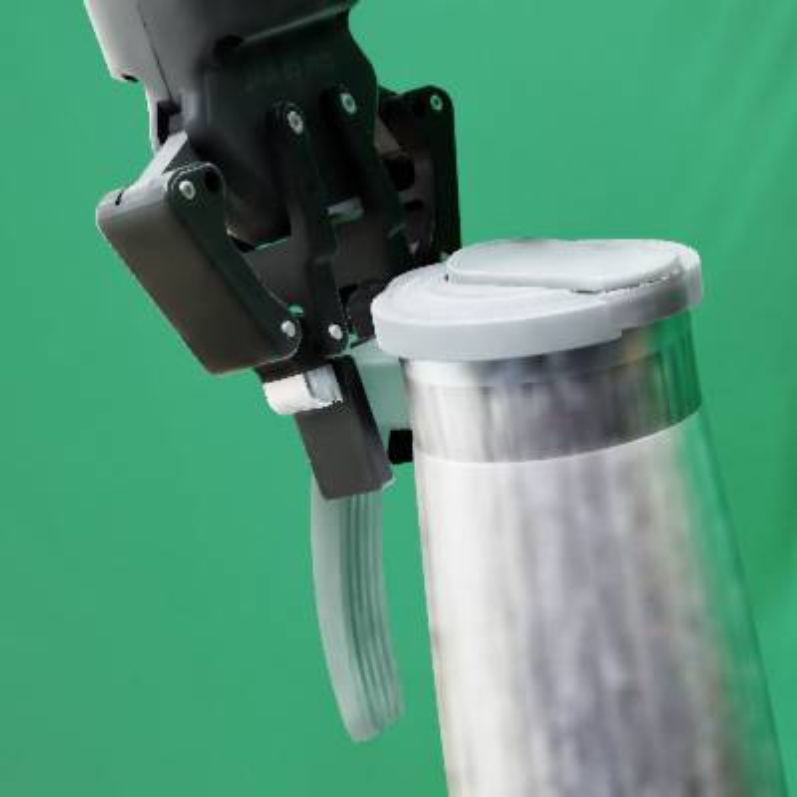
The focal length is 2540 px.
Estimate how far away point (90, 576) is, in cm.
114.0
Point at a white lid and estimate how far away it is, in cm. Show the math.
Position in the image: (540, 281)
Opposite edges: (372, 312), (700, 279)
Size in pixels = sqrt((700 - 372)**2 + (312 - 279)**2) = 330 px
Real size ~ 8.5 cm
Depth = focal length * real size / size in pixels = 2540 * 8.5 / 330 = 65.4 cm
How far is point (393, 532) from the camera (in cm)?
103.9
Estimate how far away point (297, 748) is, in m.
1.110
